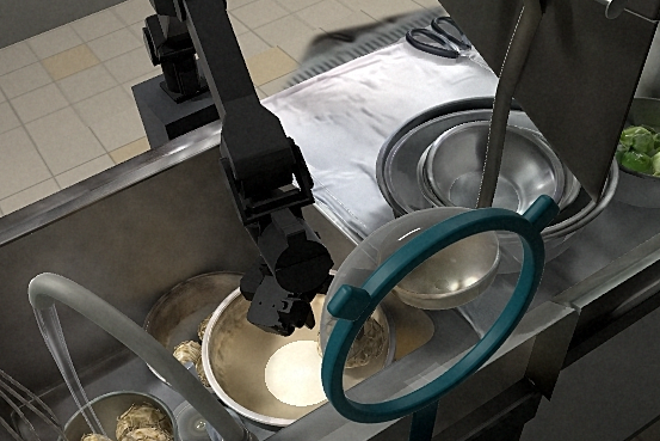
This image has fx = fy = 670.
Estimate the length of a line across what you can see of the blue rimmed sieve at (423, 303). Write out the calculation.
True span ≈ 16.7 cm
Edges: (347, 418), (487, 208)
Span in pixels = √((487 - 347)² + (418 - 208)²) = 252 px
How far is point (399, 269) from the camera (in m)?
0.380
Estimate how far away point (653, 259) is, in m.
0.577
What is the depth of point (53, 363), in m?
1.092
